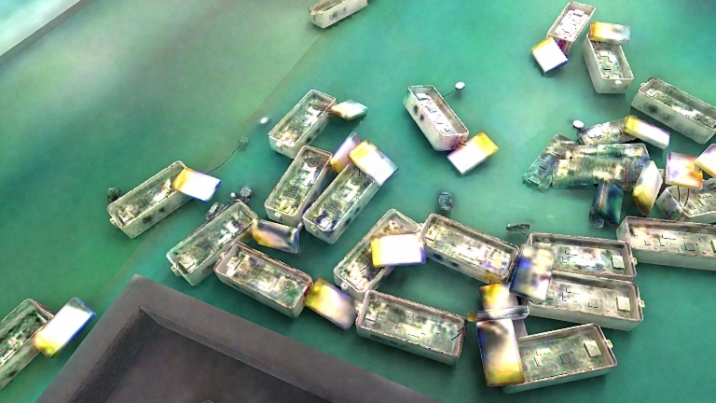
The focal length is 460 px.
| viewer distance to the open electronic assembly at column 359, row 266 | 0.271 m |
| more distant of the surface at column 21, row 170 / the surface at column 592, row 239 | the surface at column 21, row 170 |
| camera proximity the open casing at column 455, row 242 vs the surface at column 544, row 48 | the open casing at column 455, row 242 |
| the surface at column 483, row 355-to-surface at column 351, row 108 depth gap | 0.118 m |
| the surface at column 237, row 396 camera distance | 0.198 m |
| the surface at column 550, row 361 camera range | 0.232 m |
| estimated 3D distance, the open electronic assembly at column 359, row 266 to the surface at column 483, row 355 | 0.085 m |
